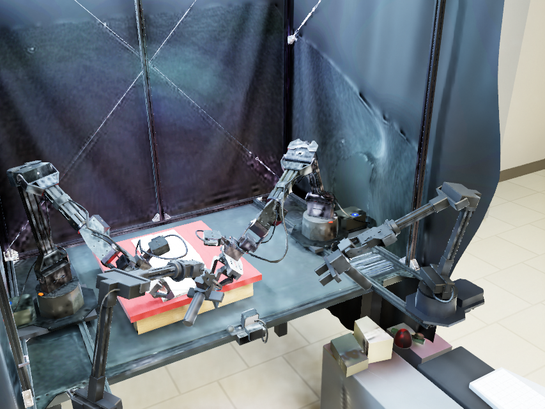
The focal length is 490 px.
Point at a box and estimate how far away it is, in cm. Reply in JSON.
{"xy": [345, 346], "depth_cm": 161.1}
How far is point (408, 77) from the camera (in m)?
1.46
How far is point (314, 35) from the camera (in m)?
1.81
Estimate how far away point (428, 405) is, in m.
1.43
